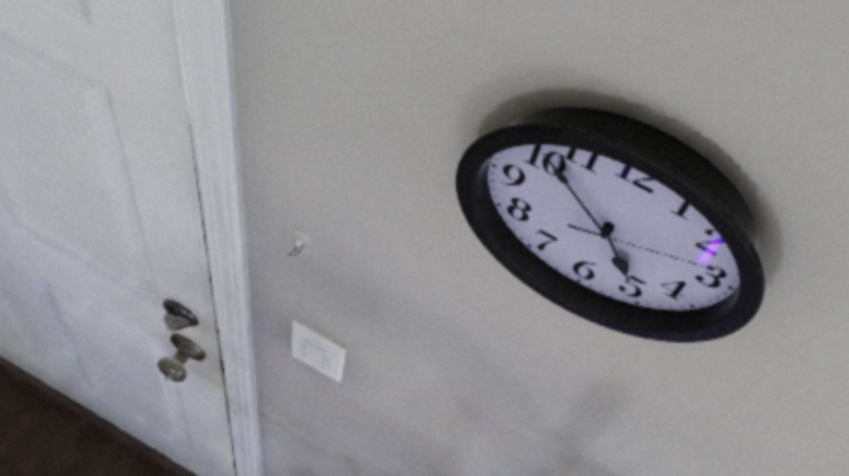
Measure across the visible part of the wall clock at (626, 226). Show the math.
Actual size: about 24.0 cm
Endpoints: (469, 148), (763, 295)
Apparent size = sqrt((763 - 469)^2 + (295 - 148)^2) = 329 px
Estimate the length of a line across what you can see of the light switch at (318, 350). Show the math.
Actual size: about 8.3 cm
Endpoints: (291, 335), (344, 366)
Apparent size = sqrt((344 - 291)^2 + (366 - 335)^2) = 61 px
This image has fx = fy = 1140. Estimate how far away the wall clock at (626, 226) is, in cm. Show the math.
Distance = focal length * actual size / apparent size = 1140 * 24.0 / 329 = 83.2 cm
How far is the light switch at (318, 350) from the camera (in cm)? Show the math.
Distance = focal length * actual size / apparent size = 1140 * 8.3 / 61 = 155.1 cm
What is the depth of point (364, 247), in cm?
120.3
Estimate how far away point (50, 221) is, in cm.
173.4
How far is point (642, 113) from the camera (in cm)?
79.6
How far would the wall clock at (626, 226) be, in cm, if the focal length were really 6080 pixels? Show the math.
Distance = focal length * actual size / apparent size = 6080 * 24.0 / 329 = 443.5 cm
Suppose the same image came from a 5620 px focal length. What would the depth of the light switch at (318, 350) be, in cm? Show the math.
Distance = focal length * actual size / apparent size = 5620 * 8.3 / 61 = 764.7 cm
